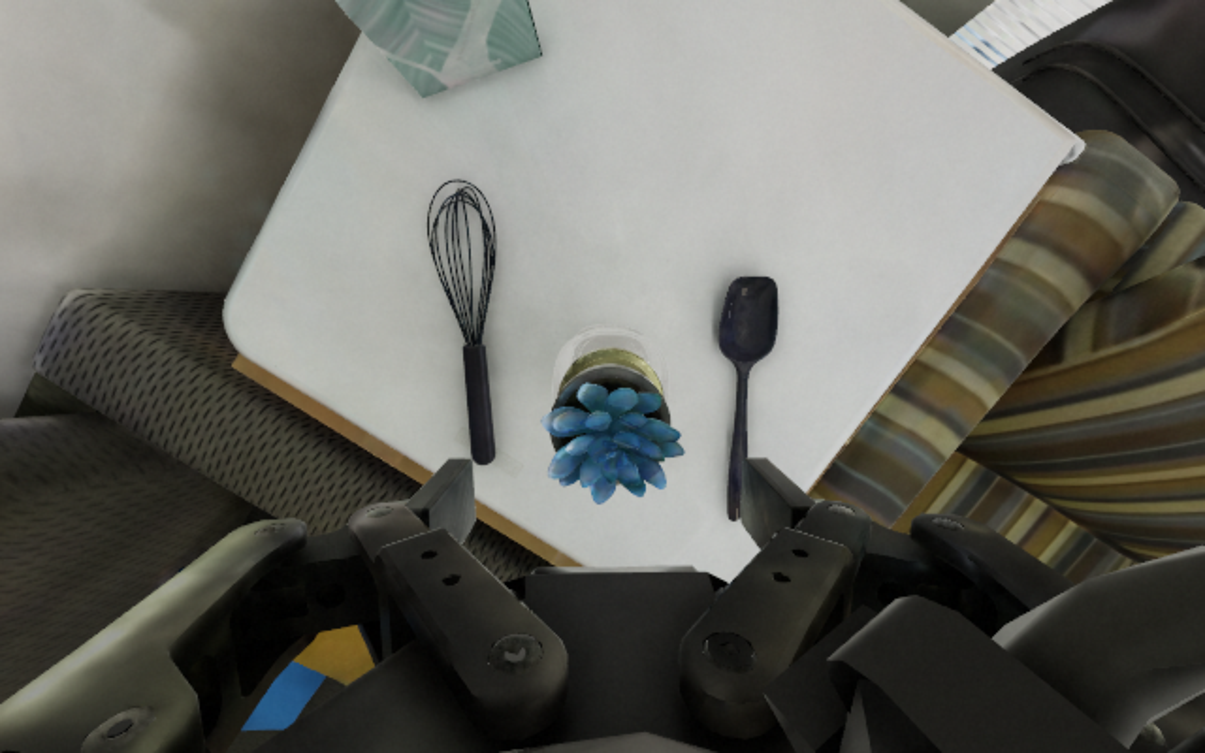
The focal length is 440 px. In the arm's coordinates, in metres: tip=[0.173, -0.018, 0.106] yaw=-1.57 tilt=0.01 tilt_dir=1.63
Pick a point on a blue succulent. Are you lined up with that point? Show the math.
Blue succulent: at (603, 433)
Where the gripper would land: (608, 435)
Gap right in the image ≈ -0.002 m
Gap up in the image ≈ -0.001 m
Image right, in the arm's axes = (cos(yaw), sin(yaw)) = (cos(-1.57), sin(-1.57)) = (0.001, -1.000)
Image up, in the arm's axes = (-sin(yaw), cos(yaw)) = (1.000, 0.001)
Move = gap right · image right + gap up · image up = -0.002 · (0.001, -1.000) + (-0.001) · (1.000, 0.001) = (-0.001, 0.002) m
Goal = tip + move = (0.173, -0.018) + (-0.001, 0.002) = (0.172, -0.016) m
Distance to move = √((-0.001)² + 0.002²) = 0.002 m
Lined up (within 0.02 m)? 0.002 < 0.02, so yes
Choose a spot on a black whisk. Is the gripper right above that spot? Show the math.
Black whisk: at (481, 422)
Where the gripper would land: (608, 435)
Gap right in the image ≈ -0.122 m
Gap up in the image ≈ -0.051 m, ignoring height (the point only appears above the landing spot because of the viewpoint)
Image right, in the arm's axes = (cos(yaw), sin(yaw)) = (cos(-1.57), sin(-1.57)) = (0.001, -1.000)
Image up, in the arm's axes = (-sin(yaw), cos(yaw)) = (1.000, 0.001)
Move = gap right · image right + gap up · image up = -0.122 · (0.001, -1.000) + (-0.051) · (1.000, 0.001) = (-0.051, 0.122) m
Goal = tip + move = (0.173, -0.018) + (-0.051, 0.122) = (0.122, 0.104) m
Distance to move = √((-0.051)² + 0.122²) = 0.132 m
Lined up (within 0.02 m)? 0.132 ≥ 0.02, so no
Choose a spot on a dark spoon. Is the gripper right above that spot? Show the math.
Dark spoon: at (744, 319)
Where the gripper would land: (608, 435)
Gap right in the image ≈ 0.131 m
Gap up in the image ≈ 0.048 m
Image right, in the arm's axes = (cos(yaw), sin(yaw)) = (cos(-1.57), sin(-1.57)) = (0.001, -1.000)
Image up, in the arm's axes = (-sin(yaw), cos(yaw)) = (1.000, 0.001)
Move = gap right · image right + gap up · image up = 0.131 · (0.001, -1.000) + 0.048 · (1.000, 0.001) = (0.048, -0.131) m
Goal = tip + move = (0.173, -0.018) + (0.048, -0.131) = (0.221, -0.149) m
Distance to move = √(0.048² + (-0.131)²) = 0.140 m
Lined up (within 0.02 m)? 0.140 ≥ 0.02, so no
